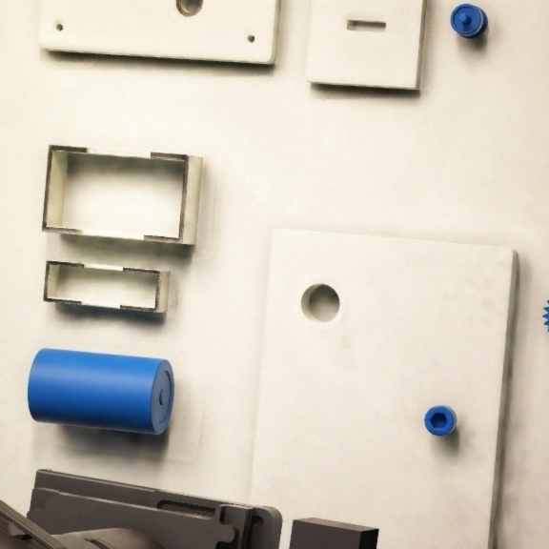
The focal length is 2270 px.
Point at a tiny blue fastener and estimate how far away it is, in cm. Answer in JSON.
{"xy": [440, 423], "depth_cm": 95.8}
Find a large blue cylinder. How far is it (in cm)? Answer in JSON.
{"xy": [66, 399], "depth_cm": 99.8}
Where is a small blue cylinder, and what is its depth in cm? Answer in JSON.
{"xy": [472, 23], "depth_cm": 96.4}
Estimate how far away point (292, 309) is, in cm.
98.7
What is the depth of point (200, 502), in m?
0.861
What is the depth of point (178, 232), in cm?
101.7
